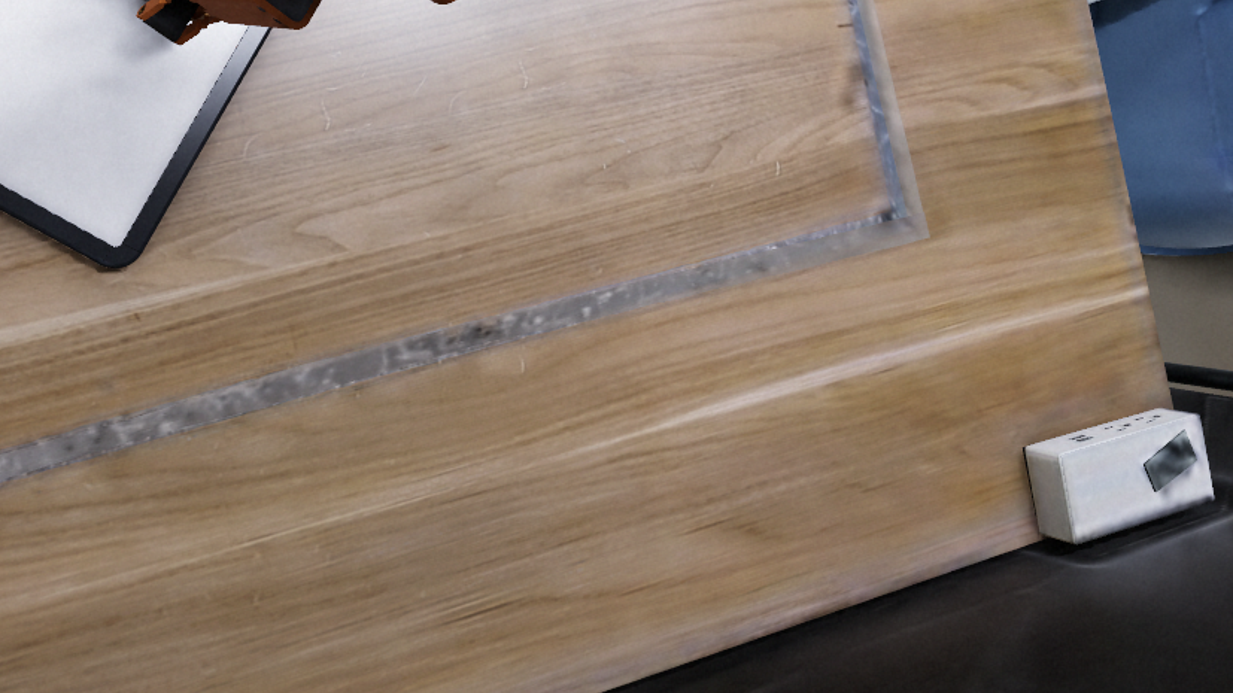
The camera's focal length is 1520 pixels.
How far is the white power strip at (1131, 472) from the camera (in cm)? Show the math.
Physical size ≈ 14.6 cm
Edges: (1033, 500), (1206, 451)
Size in the image = sqrt((1206 - 1033)^2 + (500 - 451)^2) = 180 px
Depth = focal length * physical size / size in the image = 1520 * 14.6 / 180 = 123.3 cm
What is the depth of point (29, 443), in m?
0.972
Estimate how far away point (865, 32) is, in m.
1.195
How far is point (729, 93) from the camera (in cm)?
115.3
